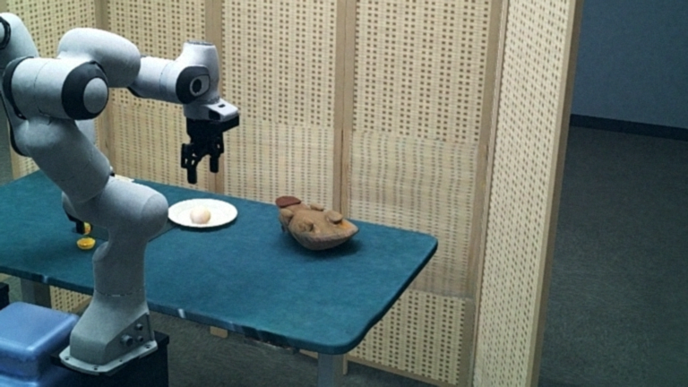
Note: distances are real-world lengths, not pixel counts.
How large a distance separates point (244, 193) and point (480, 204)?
88.4 cm

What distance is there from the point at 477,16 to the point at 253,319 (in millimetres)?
1137

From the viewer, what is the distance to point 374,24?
2981 mm

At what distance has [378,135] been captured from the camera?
309.8 cm

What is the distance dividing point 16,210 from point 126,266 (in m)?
1.00

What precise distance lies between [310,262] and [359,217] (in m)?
0.62

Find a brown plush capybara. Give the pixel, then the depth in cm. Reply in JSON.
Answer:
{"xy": [331, 233], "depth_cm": 265.3}

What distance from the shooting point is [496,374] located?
7.874ft

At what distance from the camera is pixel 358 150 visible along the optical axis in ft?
10.33

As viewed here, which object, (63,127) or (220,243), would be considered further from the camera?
(220,243)

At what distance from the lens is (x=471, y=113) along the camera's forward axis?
293.1 cm

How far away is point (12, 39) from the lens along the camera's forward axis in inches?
89.85

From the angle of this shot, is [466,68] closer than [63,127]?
No

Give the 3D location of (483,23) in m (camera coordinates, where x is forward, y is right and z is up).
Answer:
(2.824, 0.409, 0.498)

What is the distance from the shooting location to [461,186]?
9.924 feet

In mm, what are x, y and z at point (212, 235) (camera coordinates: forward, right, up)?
(2791, -380, -121)

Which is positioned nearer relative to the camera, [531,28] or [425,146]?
[531,28]

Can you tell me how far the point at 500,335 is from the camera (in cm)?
236.3
